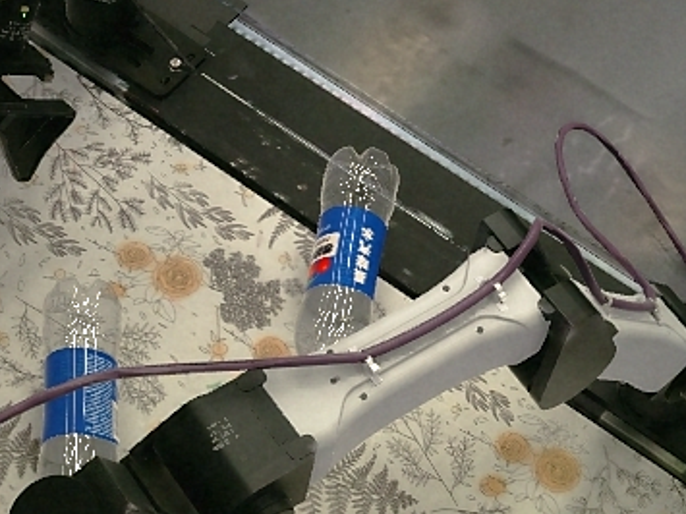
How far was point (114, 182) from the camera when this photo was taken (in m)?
1.598

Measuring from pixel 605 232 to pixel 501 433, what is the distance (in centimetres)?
22.2

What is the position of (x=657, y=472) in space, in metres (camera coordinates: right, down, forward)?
(0.259, 0.177, 1.486)

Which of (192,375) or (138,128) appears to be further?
(138,128)

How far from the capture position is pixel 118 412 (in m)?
1.483

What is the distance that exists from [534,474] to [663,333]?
0.214m

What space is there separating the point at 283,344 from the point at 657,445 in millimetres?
323

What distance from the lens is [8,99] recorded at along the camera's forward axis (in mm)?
1379

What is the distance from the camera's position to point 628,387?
1487 millimetres

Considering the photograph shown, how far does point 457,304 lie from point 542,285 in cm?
11.3

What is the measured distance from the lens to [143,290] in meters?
1.543

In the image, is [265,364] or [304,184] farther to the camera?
[304,184]

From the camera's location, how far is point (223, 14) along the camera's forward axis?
169.3cm

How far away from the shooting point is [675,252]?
1594 millimetres

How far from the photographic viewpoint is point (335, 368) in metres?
1.051

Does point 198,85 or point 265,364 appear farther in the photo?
point 198,85

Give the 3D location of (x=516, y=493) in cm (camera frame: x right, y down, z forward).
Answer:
(14.1, 19.2, 146.8)
